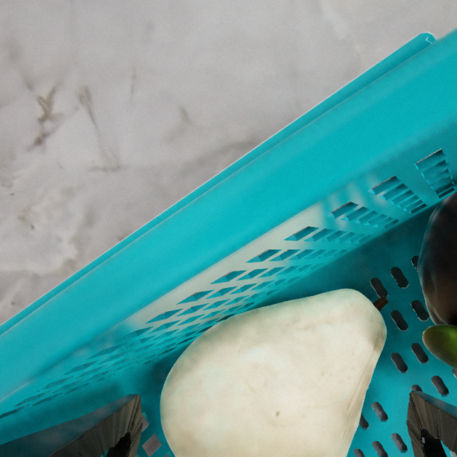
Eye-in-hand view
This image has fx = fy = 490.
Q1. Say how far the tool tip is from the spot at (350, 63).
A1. 13.1 centimeters

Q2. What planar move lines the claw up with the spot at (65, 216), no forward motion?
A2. left by 9.8 centimeters, up by 5.6 centimeters

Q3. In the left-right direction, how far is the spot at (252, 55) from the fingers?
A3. left by 0.8 centimeters

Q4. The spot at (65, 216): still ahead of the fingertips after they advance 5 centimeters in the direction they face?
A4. yes

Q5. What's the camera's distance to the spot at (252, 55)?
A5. 19.4 centimeters

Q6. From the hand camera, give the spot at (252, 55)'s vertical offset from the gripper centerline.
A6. up by 12.6 centimeters

